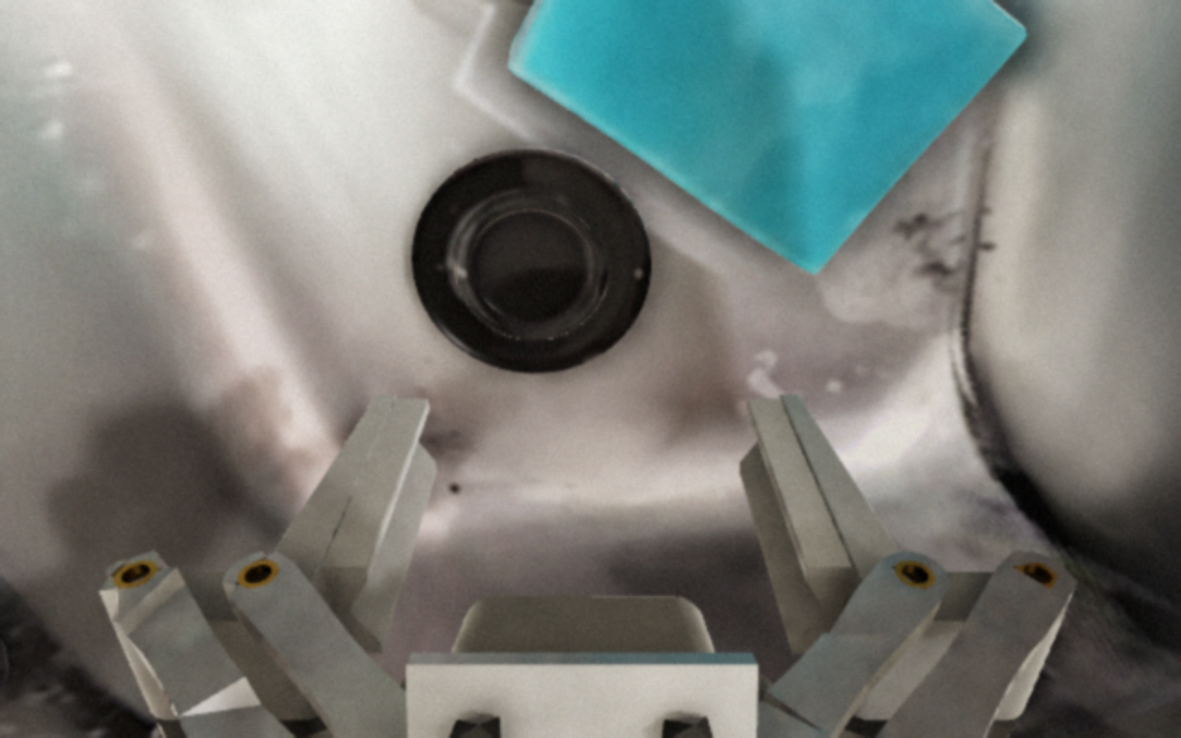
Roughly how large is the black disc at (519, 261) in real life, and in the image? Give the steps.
Real size ≈ 8.1 cm
Edge pixels: (411, 261), (651, 261)
Size in pixels = 651 − 411 = 240 px
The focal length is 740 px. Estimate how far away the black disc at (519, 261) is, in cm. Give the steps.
Distance = focal length × real size ÷ size in pixels = 740 × 8.1 ÷ 240 = 25.0 cm
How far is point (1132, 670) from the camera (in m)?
0.195
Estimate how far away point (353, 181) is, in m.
0.237
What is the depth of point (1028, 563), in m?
0.118
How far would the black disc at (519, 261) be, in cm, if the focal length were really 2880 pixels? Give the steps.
Distance = focal length × real size ÷ size in pixels = 2880 × 8.1 ÷ 240 = 97.2 cm
